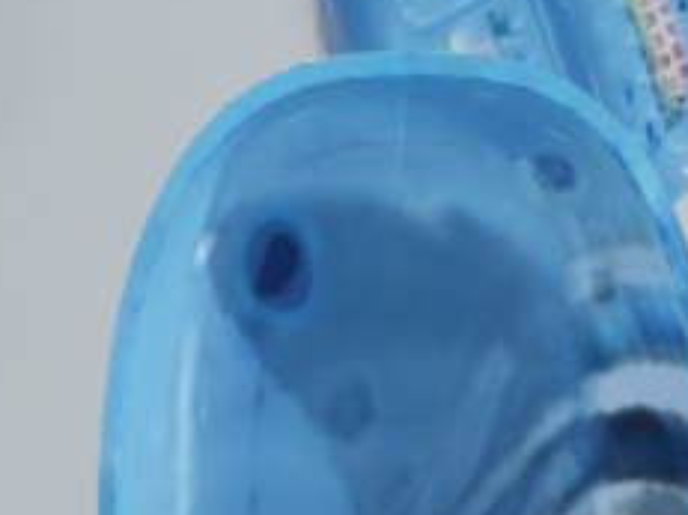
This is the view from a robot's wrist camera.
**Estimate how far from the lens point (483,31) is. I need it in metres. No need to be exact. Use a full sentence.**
Point (483,31) sits 0.28 m from the camera.

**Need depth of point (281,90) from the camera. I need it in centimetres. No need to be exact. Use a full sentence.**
The camera is separated from point (281,90) by 10 cm.

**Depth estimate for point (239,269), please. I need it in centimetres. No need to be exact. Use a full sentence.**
In this image, the depth of point (239,269) is roughly 12 cm.

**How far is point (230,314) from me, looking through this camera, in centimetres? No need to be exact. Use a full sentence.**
The camera is separated from point (230,314) by 12 cm.

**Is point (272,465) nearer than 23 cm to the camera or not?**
yes

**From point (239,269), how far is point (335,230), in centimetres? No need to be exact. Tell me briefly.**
Straight-line distance, point (239,269) to point (335,230): 1 cm.

